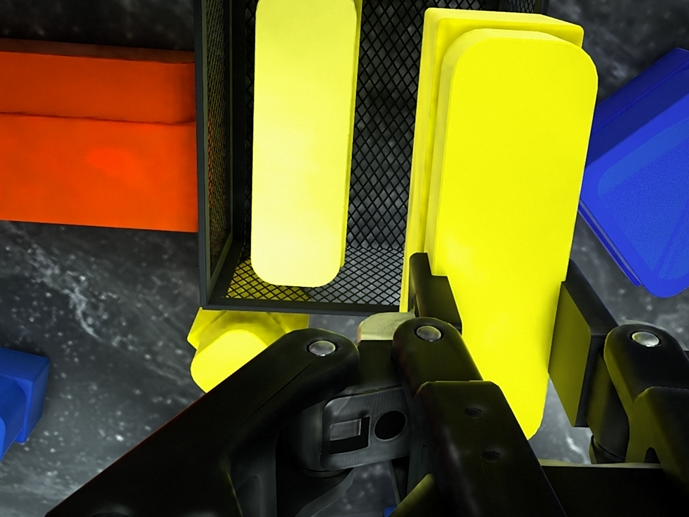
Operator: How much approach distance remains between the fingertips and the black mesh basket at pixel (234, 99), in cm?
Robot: 11.4cm
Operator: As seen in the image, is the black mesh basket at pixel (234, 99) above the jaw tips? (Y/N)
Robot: Y
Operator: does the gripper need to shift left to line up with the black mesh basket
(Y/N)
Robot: Y
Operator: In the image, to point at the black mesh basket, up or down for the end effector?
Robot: up
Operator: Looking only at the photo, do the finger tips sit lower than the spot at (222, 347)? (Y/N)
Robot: N
